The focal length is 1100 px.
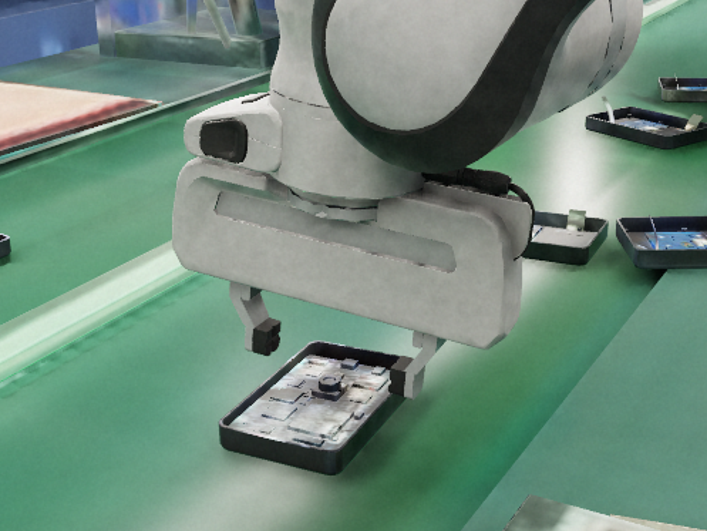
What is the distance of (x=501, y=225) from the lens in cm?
55.5

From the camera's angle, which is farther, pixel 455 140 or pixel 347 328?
pixel 347 328

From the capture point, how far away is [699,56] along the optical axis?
5.445 ft

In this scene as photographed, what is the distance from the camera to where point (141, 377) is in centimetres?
70.2

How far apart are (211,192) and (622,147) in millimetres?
697

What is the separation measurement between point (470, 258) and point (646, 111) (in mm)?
792

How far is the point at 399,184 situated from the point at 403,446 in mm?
156

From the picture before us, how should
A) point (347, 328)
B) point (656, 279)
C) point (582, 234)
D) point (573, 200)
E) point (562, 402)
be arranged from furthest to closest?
1. point (573, 200)
2. point (582, 234)
3. point (656, 279)
4. point (347, 328)
5. point (562, 402)

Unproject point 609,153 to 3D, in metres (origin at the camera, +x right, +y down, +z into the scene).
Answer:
(0.271, -0.119, 1.173)

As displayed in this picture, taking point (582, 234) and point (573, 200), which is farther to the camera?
point (573, 200)

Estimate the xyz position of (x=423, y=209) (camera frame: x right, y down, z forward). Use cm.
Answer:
(3.5, -2.8, 56.0)

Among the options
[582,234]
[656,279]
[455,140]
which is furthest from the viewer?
[582,234]

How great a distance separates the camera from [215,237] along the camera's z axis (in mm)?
618

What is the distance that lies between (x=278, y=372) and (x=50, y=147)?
25.15 inches

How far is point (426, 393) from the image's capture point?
0.68 metres

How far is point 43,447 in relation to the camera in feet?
2.04

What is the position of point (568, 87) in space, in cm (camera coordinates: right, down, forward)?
(8.9, -7.4, 45.8)

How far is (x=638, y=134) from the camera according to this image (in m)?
1.20

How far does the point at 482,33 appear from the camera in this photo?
1.296 ft

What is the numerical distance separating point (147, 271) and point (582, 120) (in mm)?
668

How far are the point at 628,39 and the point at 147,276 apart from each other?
43.7cm

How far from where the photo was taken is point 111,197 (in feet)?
3.50

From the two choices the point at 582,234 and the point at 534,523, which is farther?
the point at 582,234
